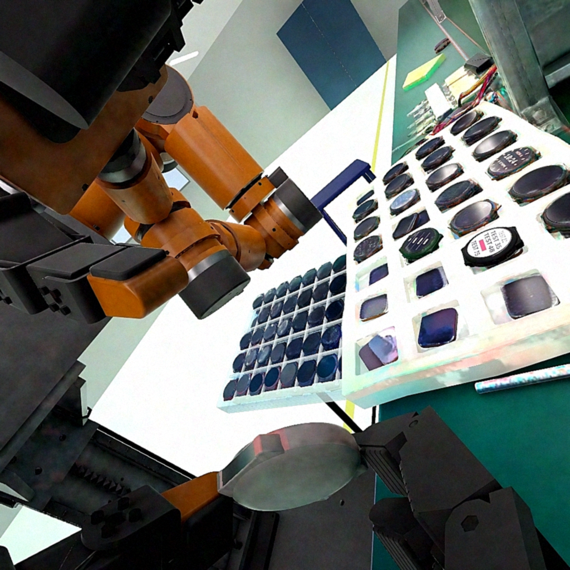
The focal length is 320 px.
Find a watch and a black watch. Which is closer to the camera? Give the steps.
Watch: at (256, 475), depth ≈ 11.5 cm
Black watch: at (492, 143), depth ≈ 47.9 cm
Compare the depths: 11.5 < 47.9
Closer to the camera: watch
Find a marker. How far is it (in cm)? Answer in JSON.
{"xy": [493, 383], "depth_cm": 29.0}
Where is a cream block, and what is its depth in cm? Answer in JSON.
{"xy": [451, 84], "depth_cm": 90.2}
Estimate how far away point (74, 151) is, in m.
0.19
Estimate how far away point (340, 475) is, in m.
0.13
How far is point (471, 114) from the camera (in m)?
0.59
